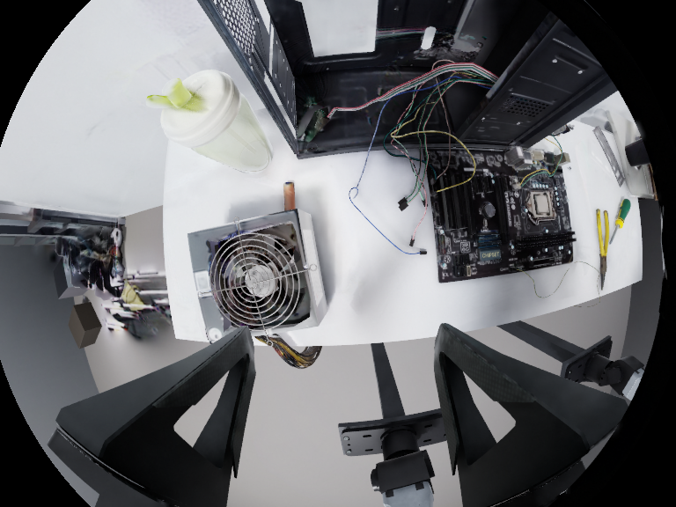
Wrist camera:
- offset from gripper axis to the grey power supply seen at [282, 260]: Left by 7.0 cm, down by 5.7 cm.
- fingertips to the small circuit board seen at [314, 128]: 34.5 cm.
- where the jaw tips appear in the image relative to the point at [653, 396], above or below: Above.
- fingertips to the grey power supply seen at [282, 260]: 21.3 cm.
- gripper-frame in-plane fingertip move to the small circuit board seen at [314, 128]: Left by 4.0 cm, up by 10.9 cm.
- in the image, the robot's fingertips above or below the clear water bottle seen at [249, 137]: Below.
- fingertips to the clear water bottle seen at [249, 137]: 25.6 cm.
